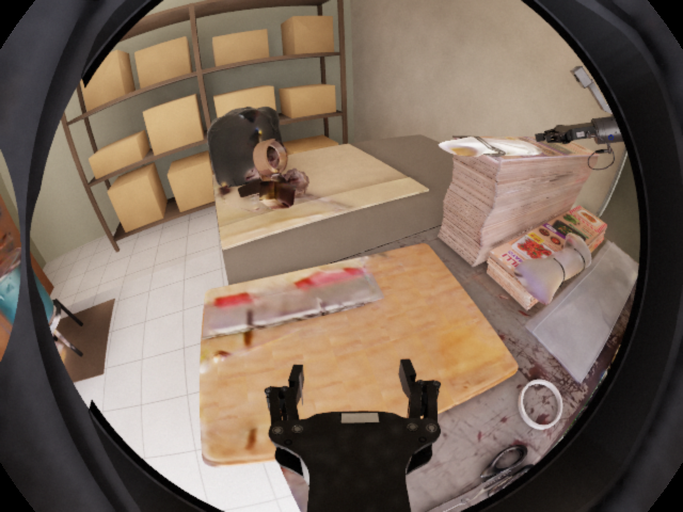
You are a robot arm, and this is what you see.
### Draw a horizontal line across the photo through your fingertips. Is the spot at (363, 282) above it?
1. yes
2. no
1

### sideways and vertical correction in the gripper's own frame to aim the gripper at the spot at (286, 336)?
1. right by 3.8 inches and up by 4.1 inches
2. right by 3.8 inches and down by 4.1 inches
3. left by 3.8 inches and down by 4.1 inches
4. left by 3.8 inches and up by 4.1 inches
3

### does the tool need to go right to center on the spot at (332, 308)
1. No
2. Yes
1

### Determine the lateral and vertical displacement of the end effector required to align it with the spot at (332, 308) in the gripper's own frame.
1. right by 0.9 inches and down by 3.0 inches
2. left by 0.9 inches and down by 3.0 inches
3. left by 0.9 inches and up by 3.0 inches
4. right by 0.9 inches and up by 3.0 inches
2

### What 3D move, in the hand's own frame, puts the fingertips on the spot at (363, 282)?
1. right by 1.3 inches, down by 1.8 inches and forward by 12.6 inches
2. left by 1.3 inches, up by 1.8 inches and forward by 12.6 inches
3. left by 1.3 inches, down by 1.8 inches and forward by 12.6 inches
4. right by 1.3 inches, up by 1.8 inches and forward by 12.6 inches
1

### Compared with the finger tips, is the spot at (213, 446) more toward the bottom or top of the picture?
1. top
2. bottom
2

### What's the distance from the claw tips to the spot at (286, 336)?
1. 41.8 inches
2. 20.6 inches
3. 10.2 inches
3

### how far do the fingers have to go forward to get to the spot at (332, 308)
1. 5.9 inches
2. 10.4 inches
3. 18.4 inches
2

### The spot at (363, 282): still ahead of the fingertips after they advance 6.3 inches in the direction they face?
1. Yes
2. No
1

